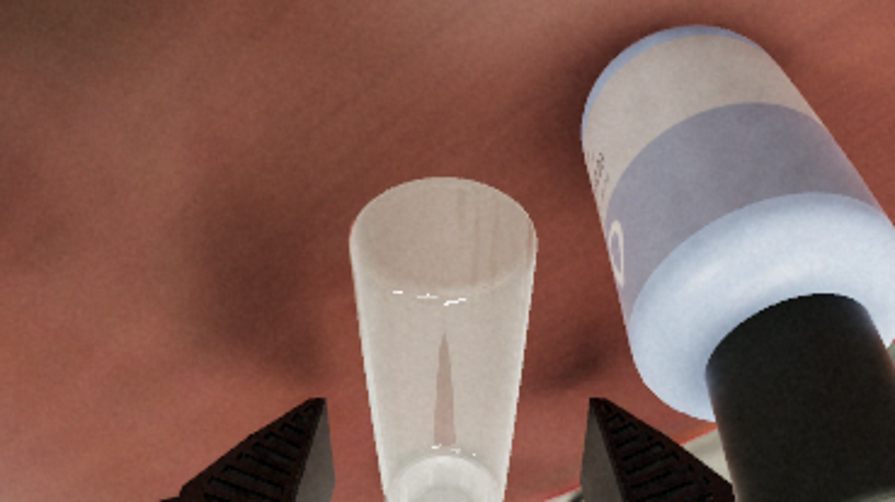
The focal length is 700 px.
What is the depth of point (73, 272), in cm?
16.9
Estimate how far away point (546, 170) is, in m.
0.148
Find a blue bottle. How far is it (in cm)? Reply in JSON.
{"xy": [704, 139], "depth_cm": 9.6}
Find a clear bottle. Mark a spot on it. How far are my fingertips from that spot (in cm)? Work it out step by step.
Where the fingertips would meet: pixel (457, 429), depth ≈ 18.0 cm
Clear bottle: pixel (479, 241), depth ≈ 13.2 cm
Forward = object depth − fingertip depth = 13.2 − 18.0 = -4.8 cm
Right of the fingertips ≈ 0.4 cm
Down from the fingertips ≈ -4.7 cm
Distance = √(forward² + right² + down²) = √((-4.8)² + 0.4² + (-4.7)²) = 6.7 cm
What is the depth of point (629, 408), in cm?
20.9
